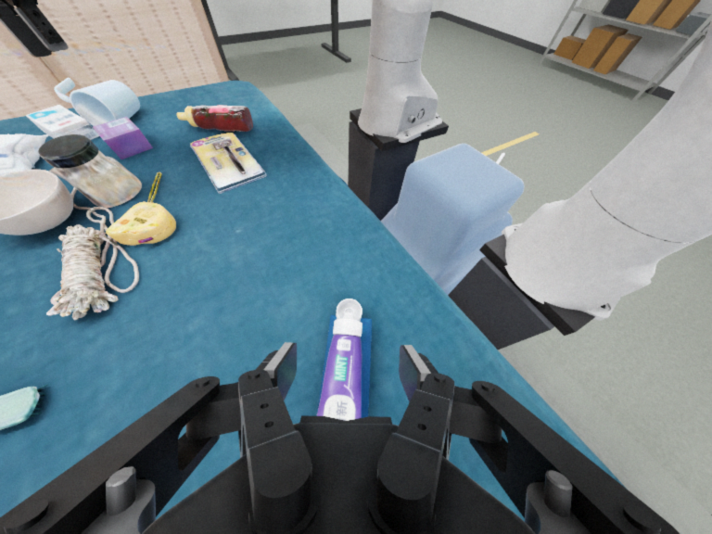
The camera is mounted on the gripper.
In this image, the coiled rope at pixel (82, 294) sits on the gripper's left.
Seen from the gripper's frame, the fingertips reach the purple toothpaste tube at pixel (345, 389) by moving 0.4 cm to the left, 6.8 cm down and 7.8 cm forward.
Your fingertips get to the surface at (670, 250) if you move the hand 33.0 cm to the right, 7.0 cm up and 8.6 cm forward.
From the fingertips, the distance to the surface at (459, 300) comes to 41.5 cm.
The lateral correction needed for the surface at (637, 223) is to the right.
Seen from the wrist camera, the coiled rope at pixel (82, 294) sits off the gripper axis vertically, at 1.6 cm up.
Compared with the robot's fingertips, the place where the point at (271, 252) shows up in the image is higher.
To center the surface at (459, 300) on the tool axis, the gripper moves 23.5 cm to the right and 3.3 cm down.
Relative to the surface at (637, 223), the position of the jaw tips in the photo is lower.
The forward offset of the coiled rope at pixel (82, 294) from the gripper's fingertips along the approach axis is 15.1 cm.
